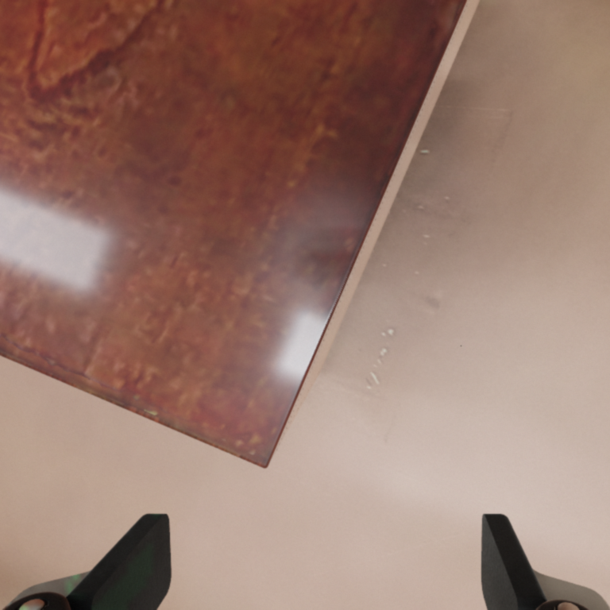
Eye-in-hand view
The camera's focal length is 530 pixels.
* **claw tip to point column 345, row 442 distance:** 12.3 inches
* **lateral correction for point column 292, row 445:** Left
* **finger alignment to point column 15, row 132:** Left: 5.9 inches, up: 5.2 inches
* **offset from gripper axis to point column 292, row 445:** Left: 2.5 inches, down: 3.4 inches
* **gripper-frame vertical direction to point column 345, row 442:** Down
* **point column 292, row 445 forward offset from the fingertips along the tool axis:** 11.9 inches
